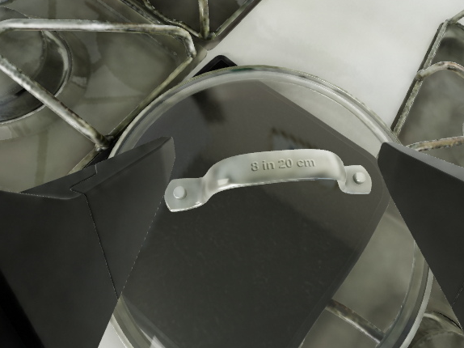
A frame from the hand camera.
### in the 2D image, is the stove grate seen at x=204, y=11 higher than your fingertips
Yes.

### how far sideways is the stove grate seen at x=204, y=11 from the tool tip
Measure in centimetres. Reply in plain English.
4.9 centimetres to the left.

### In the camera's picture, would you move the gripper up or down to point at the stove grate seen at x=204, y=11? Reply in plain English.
Head up to aim at the stove grate seen at x=204, y=11.

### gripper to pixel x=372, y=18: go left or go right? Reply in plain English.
The answer is right.

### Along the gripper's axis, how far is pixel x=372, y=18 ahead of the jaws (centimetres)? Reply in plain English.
Roughly 21.5 centimetres.

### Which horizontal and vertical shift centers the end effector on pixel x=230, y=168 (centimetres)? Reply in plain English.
The move is 2.0 centimetres to the left and 1.2 centimetres down.

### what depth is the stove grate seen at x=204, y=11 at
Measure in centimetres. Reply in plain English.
That's 20.8 centimetres.

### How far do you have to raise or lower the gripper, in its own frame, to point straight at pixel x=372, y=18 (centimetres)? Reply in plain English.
Moving 4.4 centimetres up aligns it.

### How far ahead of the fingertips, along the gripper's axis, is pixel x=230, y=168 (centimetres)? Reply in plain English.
It's 0.6 centimetres.

